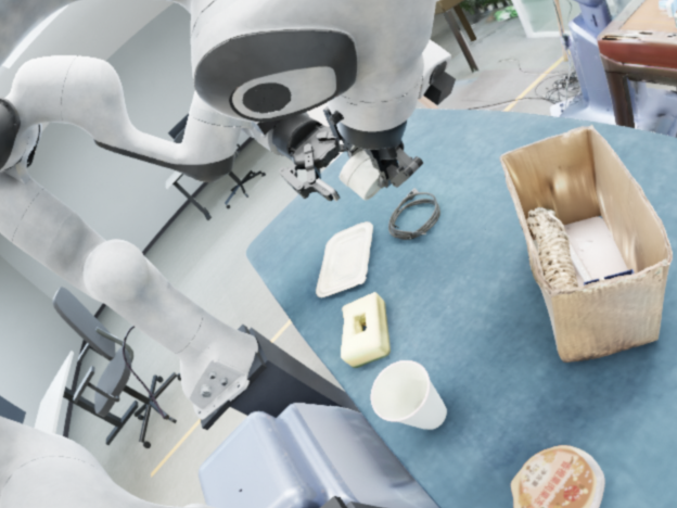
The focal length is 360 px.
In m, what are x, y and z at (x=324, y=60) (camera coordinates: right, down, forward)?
(-0.010, -0.118, 0.199)

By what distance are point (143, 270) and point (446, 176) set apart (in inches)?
24.41

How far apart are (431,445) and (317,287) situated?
0.425 metres

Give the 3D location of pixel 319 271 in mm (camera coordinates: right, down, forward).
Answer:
(-42, 39, 796)

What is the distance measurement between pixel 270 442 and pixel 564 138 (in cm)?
62.3

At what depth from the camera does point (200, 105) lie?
51.2 centimetres

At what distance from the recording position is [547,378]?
1.179 feet

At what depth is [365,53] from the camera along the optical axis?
8.48 inches

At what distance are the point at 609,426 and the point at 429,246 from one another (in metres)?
0.428

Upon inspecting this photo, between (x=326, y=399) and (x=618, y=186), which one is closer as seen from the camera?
(x=618, y=186)

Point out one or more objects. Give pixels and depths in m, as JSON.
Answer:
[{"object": "cardboard box", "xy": [580, 177], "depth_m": 0.411}, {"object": "yellow foam block", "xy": [365, 346], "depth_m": 0.522}, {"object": "black cable", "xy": [397, 212], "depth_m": 0.749}, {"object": "white plastic lid", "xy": [344, 258], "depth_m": 0.764}, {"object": "orange jelly cup", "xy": [575, 482], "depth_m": 0.227}, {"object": "white paper cup", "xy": [403, 381], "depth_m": 0.419}]

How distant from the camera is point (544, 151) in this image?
1.327ft

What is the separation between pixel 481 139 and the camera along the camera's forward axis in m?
0.762

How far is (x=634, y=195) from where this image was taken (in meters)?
0.280

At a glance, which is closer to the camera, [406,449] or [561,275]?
[561,275]

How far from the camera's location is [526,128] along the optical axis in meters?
0.689

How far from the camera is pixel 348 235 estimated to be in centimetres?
81.2

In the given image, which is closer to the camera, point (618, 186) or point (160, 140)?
point (618, 186)
